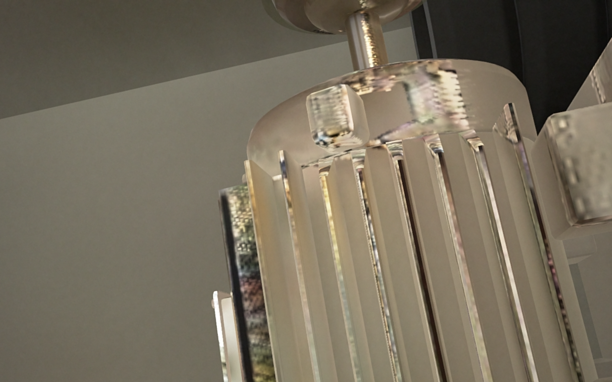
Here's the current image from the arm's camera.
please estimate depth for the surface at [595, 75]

31.6 centimetres

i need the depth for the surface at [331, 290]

27.9 centimetres

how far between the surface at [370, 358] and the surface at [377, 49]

16.6 centimetres

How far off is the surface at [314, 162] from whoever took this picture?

29.0 centimetres

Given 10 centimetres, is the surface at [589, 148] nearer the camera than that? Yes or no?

No

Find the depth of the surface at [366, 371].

24.8 centimetres

